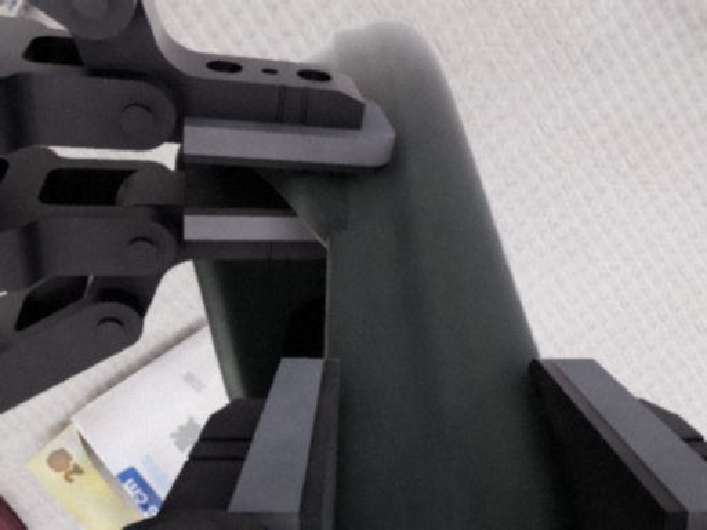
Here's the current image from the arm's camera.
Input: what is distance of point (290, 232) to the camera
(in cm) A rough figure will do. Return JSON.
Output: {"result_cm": 13}
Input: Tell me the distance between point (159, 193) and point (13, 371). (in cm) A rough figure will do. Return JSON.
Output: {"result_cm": 5}
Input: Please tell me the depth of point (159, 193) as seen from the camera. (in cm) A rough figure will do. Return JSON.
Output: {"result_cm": 13}
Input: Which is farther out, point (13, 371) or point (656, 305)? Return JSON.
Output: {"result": "point (656, 305)"}
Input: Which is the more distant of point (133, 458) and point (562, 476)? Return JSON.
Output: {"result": "point (133, 458)"}
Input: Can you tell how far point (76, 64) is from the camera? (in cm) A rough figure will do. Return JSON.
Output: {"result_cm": 12}
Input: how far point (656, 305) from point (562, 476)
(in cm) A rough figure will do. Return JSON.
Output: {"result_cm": 39}
